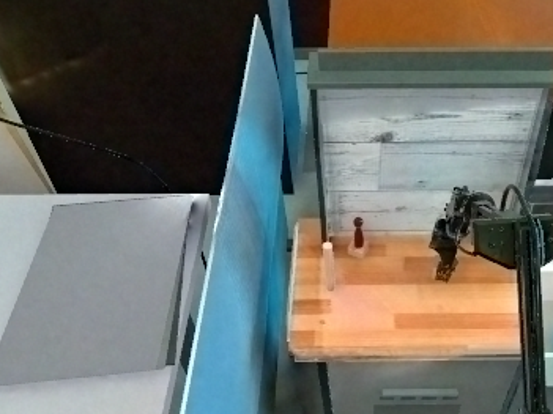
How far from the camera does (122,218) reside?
3.261 feet

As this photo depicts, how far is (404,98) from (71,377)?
0.580 metres

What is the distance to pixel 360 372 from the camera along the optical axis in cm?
105.7

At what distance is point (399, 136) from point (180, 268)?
38.2 centimetres

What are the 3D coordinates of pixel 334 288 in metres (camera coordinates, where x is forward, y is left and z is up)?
(1.073, -0.103, -0.142)

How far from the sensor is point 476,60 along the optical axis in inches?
33.05

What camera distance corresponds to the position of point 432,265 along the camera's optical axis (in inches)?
42.57

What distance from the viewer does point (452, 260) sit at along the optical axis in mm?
988

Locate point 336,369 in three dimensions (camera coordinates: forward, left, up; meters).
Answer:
(1.054, -0.104, -0.277)

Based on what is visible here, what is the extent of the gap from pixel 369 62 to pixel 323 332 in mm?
437

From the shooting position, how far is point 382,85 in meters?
0.858

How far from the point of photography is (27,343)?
2.822 feet

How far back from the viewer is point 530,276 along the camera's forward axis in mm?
636

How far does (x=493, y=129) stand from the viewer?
0.930 metres

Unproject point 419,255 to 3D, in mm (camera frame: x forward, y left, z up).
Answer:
(1099, -259, -88)
